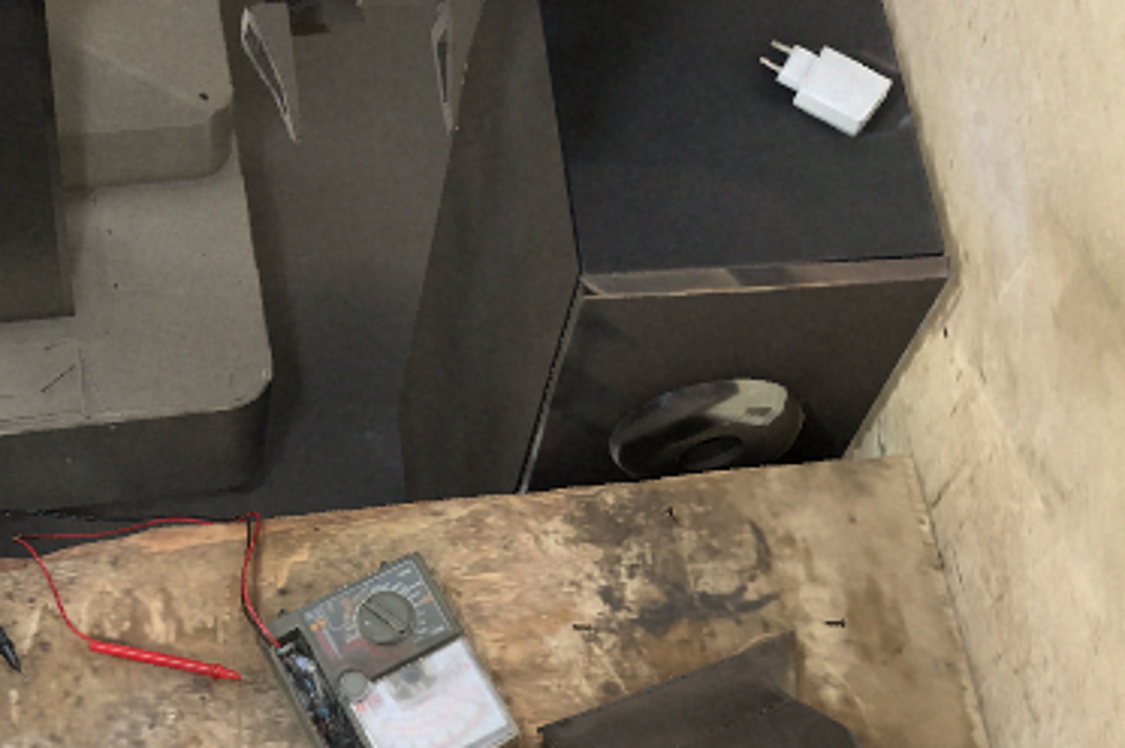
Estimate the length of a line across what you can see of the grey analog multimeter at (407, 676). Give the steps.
Real size ~ 12.6 cm
Edge pixels: (302, 732), (469, 644)
Size in the image = sqrt((469 - 302)**2 + (732 - 644)**2) = 189 px
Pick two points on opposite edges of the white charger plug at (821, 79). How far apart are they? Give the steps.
Real size ~ 5.1 cm
Edge pixels: (804, 111), (837, 51)
Size in the image = sqrt((837 - 804)**2 + (111 - 51)**2) = 68 px
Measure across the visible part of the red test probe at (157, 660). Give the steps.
Real size ~ 10.9 cm
Edge pixels: (87, 646), (247, 678)
Size in the image = sqrt((247 - 87)**2 + (678 - 646)**2) = 163 px
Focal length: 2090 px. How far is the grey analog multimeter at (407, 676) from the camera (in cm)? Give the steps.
Distance from the camera = focal length * real size / size in the image = 2090 * 12.6 / 189 = 139.3 cm
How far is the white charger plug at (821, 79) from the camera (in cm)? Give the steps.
Distance from the camera = focal length * real size / size in the image = 2090 * 5.1 / 68 = 156.8 cm
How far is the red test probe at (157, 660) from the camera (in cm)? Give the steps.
Distance from the camera = focal length * real size / size in the image = 2090 * 10.9 / 163 = 139.8 cm
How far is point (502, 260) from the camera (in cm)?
170.3
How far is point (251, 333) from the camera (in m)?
2.13
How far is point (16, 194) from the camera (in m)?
1.91
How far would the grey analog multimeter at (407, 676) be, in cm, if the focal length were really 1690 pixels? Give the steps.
Distance from the camera = focal length * real size / size in the image = 1690 * 12.6 / 189 = 112.7 cm
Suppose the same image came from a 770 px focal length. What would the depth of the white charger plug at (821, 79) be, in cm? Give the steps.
Distance from the camera = focal length * real size / size in the image = 770 * 5.1 / 68 = 57.7 cm
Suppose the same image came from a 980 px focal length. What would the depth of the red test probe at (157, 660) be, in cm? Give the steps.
Distance from the camera = focal length * real size / size in the image = 980 * 10.9 / 163 = 65.5 cm
